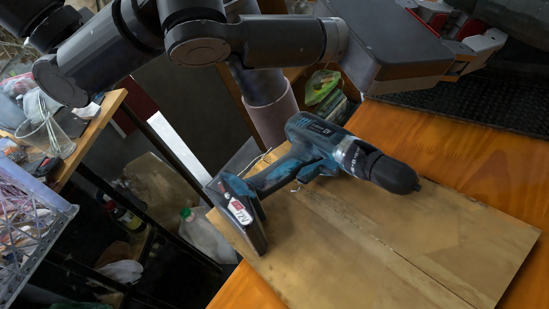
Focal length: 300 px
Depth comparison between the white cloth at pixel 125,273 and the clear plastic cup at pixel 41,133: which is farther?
white cloth
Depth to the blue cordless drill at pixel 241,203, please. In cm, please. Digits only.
38.7
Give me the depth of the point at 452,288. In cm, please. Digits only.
31.8
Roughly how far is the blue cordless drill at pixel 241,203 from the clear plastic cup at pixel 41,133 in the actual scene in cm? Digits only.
69.1
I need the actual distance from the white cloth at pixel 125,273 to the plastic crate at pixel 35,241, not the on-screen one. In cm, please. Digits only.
38.7
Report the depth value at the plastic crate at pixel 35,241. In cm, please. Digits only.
65.9
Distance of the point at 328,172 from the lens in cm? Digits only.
42.4
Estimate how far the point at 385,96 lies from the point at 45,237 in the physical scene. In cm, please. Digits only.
73.7
